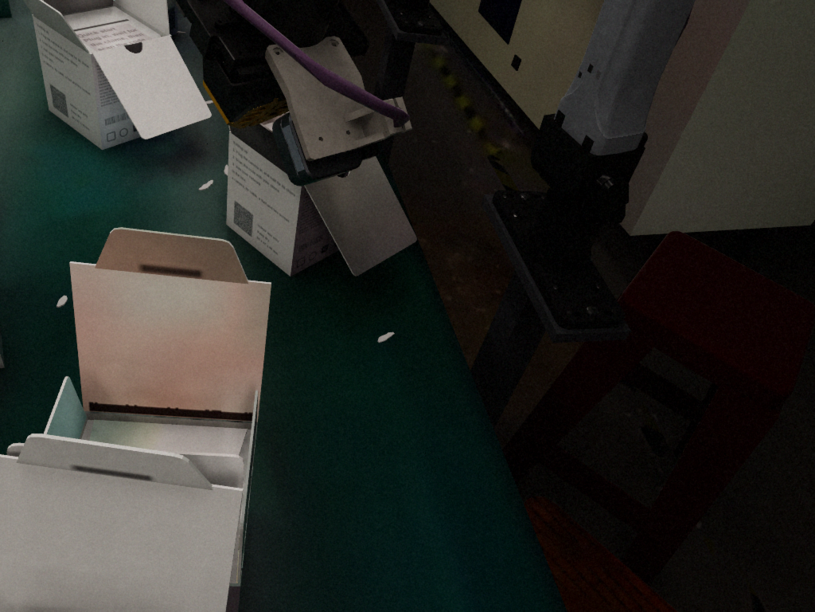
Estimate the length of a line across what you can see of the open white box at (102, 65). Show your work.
Actual size ≈ 13.7 cm
Endpoints: (43, 79), (176, 48)
Size in pixels = sqrt((176 - 43)^2 + (79 - 48)^2) = 137 px
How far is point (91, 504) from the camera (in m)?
0.23
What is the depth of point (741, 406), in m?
0.99
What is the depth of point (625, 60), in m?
0.49
